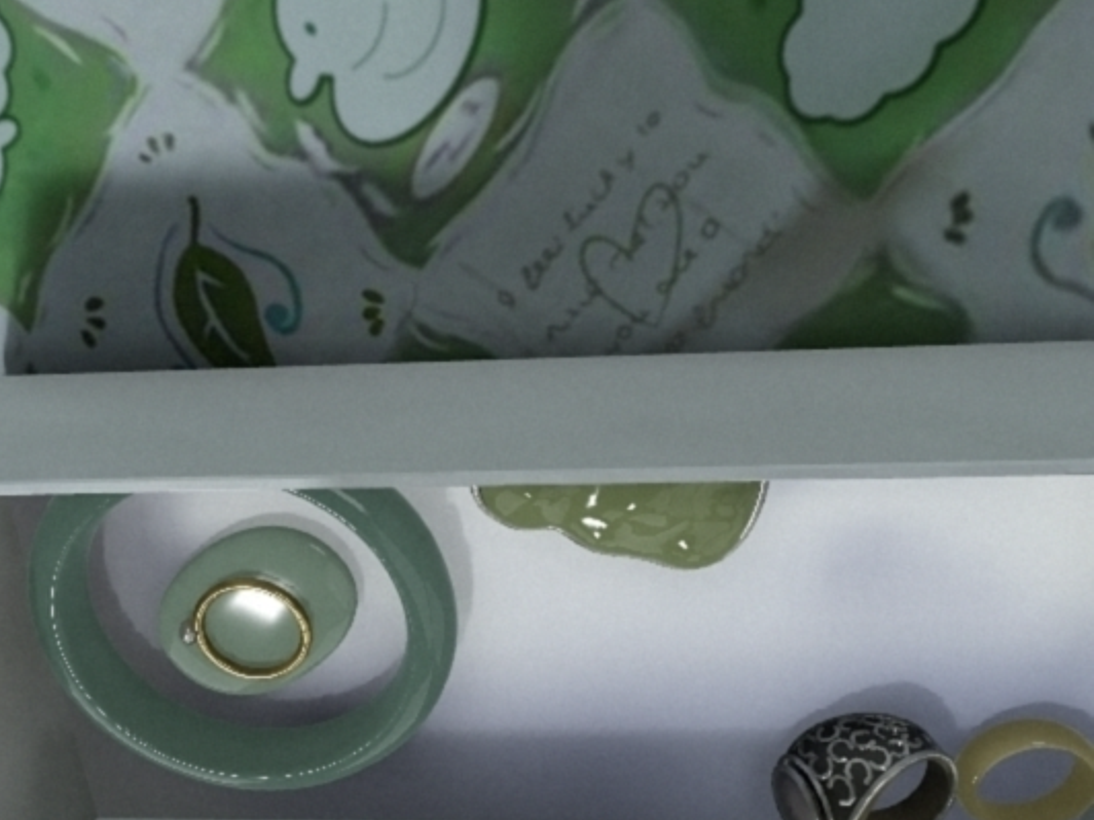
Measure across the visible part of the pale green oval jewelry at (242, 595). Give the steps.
Real size ≈ 2.8 cm
Endpoints: (199, 552), (314, 667)
Apparent size = √((314 - 199)² + (667 - 552)²) = 163 px
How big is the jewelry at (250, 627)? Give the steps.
Real size ≈ 2.0 cm
Endpoints: (203, 594), (301, 663)
Apparent size = √((301 - 203)² + (663 - 594)²) = 120 px
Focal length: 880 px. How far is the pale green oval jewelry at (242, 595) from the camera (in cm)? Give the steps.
Depth = focal length × real size / apparent size = 880 × 2.8 / 163 = 15.1 cm
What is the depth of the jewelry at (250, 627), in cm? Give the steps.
Depth = focal length × real size / apparent size = 880 × 2.0 / 120 = 14.7 cm
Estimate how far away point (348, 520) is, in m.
0.131
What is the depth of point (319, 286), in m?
0.138
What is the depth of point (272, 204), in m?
0.133
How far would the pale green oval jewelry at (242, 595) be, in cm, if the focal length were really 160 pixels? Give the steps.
Depth = focal length × real size / apparent size = 160 × 2.8 / 163 = 2.7 cm
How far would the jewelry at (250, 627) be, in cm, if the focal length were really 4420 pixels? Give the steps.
Depth = focal length × real size / apparent size = 4420 × 2.0 / 120 = 73.7 cm
